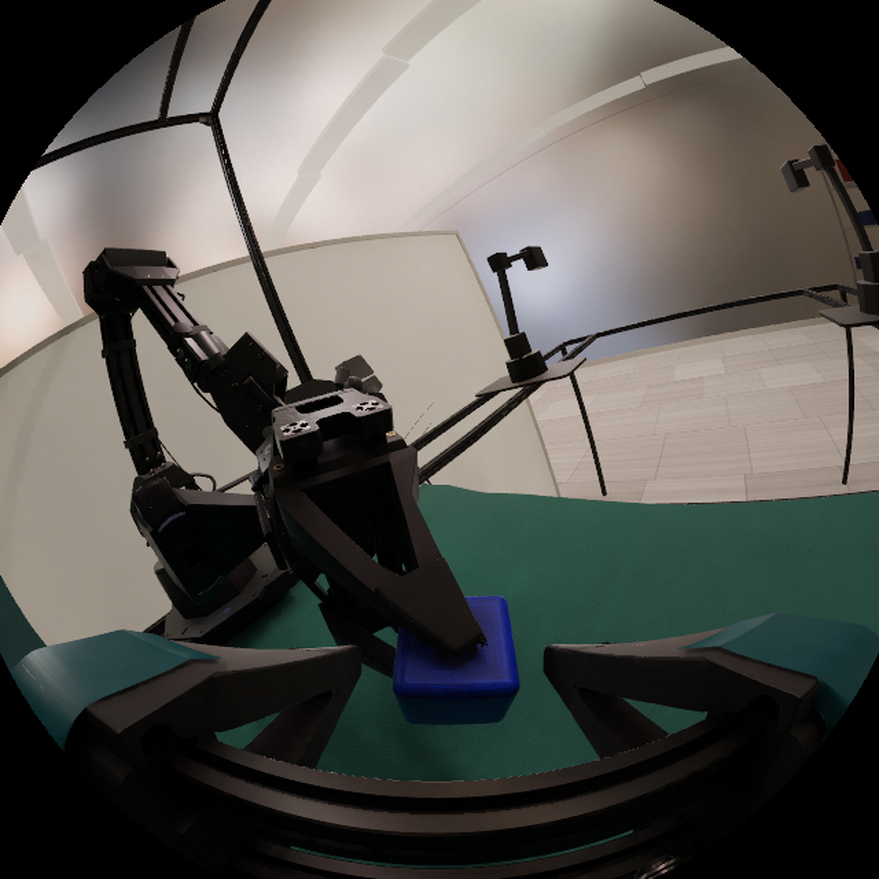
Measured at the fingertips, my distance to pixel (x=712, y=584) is 7 in.
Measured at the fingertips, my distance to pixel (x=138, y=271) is 16 in.
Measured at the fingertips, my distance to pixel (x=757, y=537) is 9 in.
